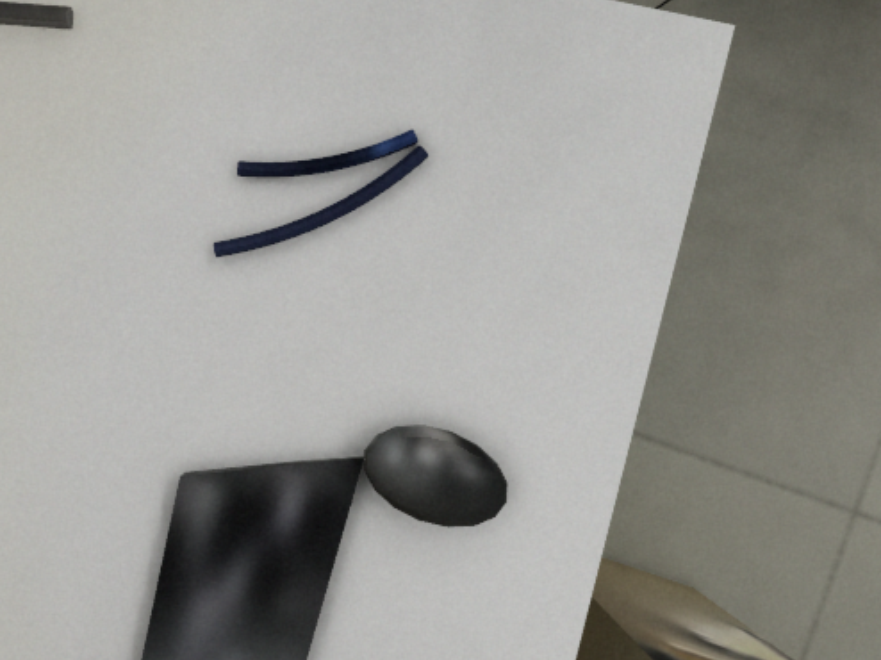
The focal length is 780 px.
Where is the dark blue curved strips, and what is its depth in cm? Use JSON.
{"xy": [387, 179], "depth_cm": 50.6}
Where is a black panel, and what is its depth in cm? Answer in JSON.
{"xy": [280, 559], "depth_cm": 50.2}
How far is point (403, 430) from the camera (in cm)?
49.0
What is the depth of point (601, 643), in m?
0.869
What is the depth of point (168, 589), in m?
0.502
